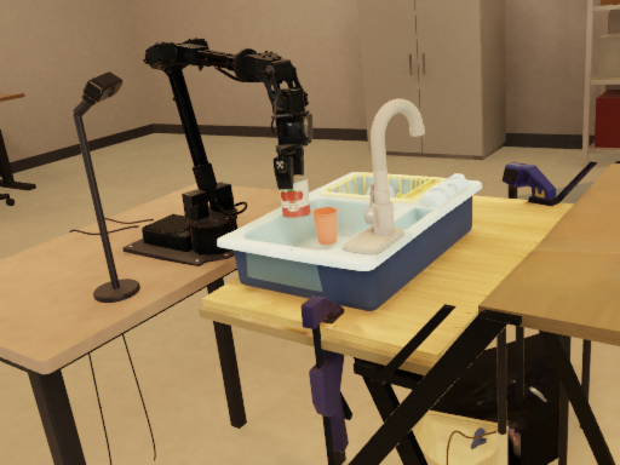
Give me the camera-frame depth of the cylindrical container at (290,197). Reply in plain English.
The z-distance from the camera to the cylindrical container at (290,197) is 99.9 cm.
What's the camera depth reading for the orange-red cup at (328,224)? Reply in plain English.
The distance from the camera to the orange-red cup at (328,224) is 104.6 cm.
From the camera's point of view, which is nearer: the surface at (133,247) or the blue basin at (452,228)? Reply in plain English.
Between the surface at (133,247) and the blue basin at (452,228), the one more in the foreground is the blue basin at (452,228).
